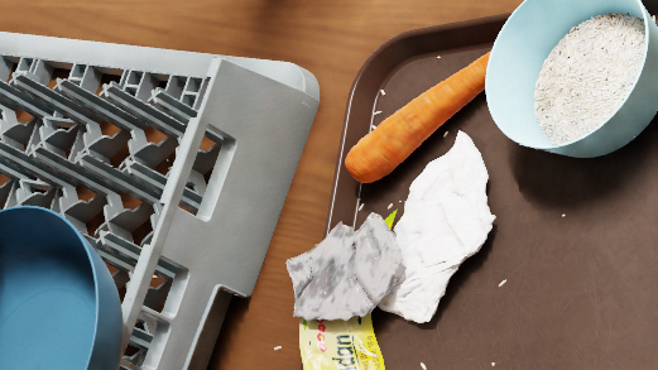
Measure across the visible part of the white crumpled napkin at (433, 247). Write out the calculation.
Real size ≈ 12.0 cm
Edges: (404, 318), (476, 147)
Apparent size = √((476 - 404)² + (318 - 147)²) = 186 px
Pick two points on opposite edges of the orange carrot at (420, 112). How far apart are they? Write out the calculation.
Real size ≈ 2.6 cm
Edges: (410, 101), (436, 130)
Apparent size = √((436 - 410)² + (130 - 101)²) = 39 px
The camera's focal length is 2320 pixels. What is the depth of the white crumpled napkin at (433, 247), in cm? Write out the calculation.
Distance = focal length × real size / apparent size = 2320 × 12.0 / 186 = 149.7 cm
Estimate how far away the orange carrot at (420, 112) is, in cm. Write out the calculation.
Distance = focal length × real size / apparent size = 2320 × 2.6 / 39 = 154.7 cm
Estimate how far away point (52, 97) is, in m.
1.763
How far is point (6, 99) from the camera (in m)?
1.807
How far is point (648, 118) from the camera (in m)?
1.421
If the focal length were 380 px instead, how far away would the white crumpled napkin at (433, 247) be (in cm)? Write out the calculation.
Distance = focal length × real size / apparent size = 380 × 12.0 / 186 = 24.5 cm
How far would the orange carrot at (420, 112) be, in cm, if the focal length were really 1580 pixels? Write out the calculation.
Distance = focal length × real size / apparent size = 1580 × 2.6 / 39 = 105.3 cm
